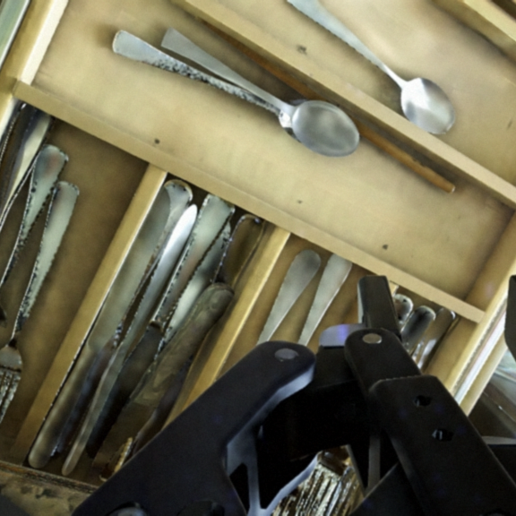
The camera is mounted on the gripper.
Q1. wrist cam: the table knife at (x=109, y=321) above or below the jaws' center line, how far
Answer in centimeters.
A1. In the tool frame, the table knife at (x=109, y=321)'s up/down displacement from the approach line is 11.4 cm down.

Q2. Shift the hand to face the long teaspoon at (x=130, y=48): how much over and up or down in centimeters?
A2. The horizontal and vertical correction to target the long teaspoon at (x=130, y=48) is 16.3 cm to the left and 6.8 cm up.

Q3. would 50 cm of forward travel leave the gripper short of the table knife at (x=109, y=321)
Answer yes or no.
A3. No.

Q4. How far into the scene is the long teaspoon at (x=130, y=48), counting from the camera in centimeters?
A4. From the lens, the long teaspoon at (x=130, y=48) is about 37.2 cm away.

Q5. would 7 cm of forward travel leave the gripper short of the surface at (x=37, y=408)
Answer yes or no.
A5. Yes.

